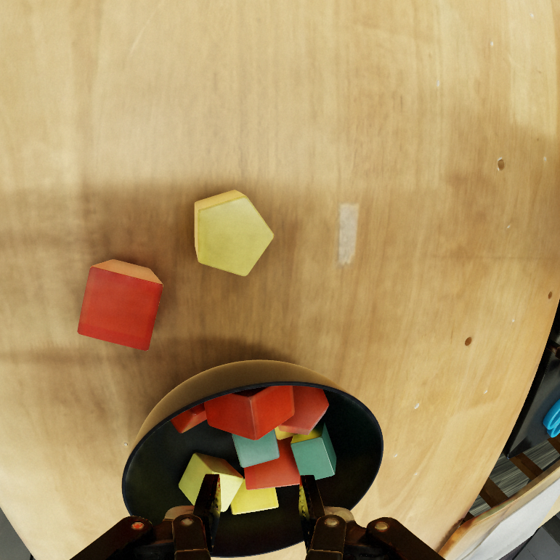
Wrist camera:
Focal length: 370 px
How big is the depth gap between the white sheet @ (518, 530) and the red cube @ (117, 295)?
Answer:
13.7 inches.
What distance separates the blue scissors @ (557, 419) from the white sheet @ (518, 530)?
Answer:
13.1 inches.
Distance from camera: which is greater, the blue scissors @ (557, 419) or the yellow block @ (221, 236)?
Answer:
The blue scissors.
